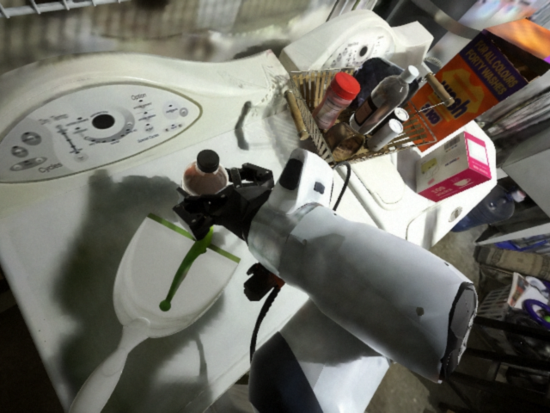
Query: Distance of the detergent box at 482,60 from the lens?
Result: Roughly 56.9 cm.
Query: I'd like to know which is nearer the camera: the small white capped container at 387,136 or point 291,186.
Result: point 291,186
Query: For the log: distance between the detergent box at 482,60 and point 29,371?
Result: 185.8 cm or so.
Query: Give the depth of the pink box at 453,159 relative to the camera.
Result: It's roughly 61.6 cm from the lens.
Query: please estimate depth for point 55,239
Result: Point 55,239 sits about 38.6 cm away.
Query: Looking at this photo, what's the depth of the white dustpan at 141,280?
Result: I'd say 40.8 cm.
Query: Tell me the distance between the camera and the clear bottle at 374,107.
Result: Approximately 59.4 cm.
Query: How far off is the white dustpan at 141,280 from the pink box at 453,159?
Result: About 75.8 cm.
